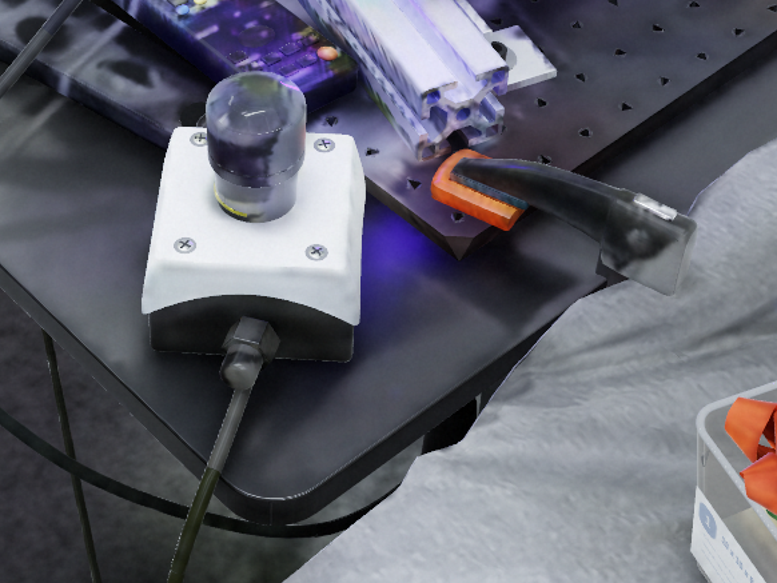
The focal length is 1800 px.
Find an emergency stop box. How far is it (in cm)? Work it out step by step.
Pixel: (273, 291)
Edges: (238, 389), (286, 78)
Span in pixels = sqrt((286 - 238)^2 + (389 - 78)^2) = 315 px
Physical span ≈ 11.5 cm
Depth = focal length * physical span / span in pixels = 1800 * 11.5 / 315 = 65.7 cm
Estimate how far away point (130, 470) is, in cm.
154.7
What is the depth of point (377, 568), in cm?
62.8
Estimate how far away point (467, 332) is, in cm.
70.2
